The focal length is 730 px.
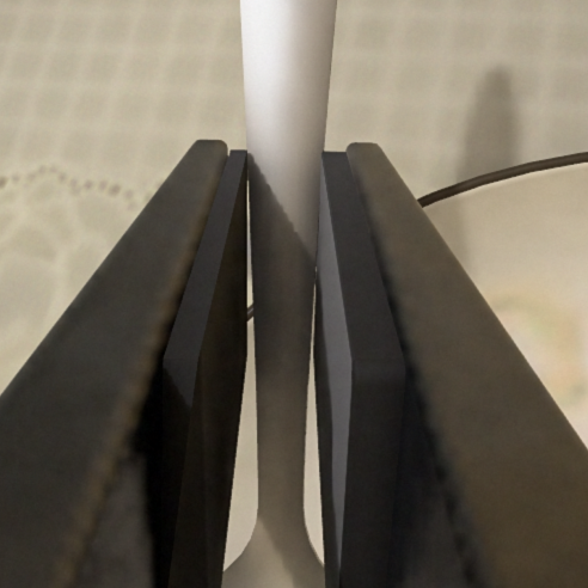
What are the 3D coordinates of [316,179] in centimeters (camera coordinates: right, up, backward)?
(0.3, 1.4, -8.8)

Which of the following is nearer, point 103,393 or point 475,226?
point 103,393

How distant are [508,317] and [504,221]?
0.066 ft

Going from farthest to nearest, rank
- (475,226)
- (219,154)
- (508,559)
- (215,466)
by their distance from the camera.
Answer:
(475,226) > (219,154) > (215,466) > (508,559)

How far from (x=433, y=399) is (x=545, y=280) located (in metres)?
0.114

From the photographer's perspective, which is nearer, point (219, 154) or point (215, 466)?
point (215, 466)

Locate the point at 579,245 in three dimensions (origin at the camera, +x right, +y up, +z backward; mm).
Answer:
(54, 9, -140)

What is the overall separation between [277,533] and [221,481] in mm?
36

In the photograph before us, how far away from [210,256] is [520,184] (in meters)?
0.091

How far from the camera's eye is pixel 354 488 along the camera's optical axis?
4.5cm

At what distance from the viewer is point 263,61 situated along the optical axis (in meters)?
0.087

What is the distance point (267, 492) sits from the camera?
0.305ft

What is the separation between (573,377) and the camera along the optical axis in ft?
0.473

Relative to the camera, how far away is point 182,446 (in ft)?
0.139

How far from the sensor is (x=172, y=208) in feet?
0.208

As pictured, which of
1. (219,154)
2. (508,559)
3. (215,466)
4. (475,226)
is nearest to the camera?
(508,559)

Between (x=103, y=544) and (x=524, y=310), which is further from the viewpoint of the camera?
(x=524, y=310)

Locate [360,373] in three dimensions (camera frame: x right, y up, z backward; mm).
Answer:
(4, -4, -42)

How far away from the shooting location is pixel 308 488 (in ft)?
0.484

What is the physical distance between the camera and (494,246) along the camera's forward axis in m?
0.141

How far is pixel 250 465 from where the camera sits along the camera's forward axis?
0.145 meters

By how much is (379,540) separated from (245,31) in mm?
63

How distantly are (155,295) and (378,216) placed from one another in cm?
2.3
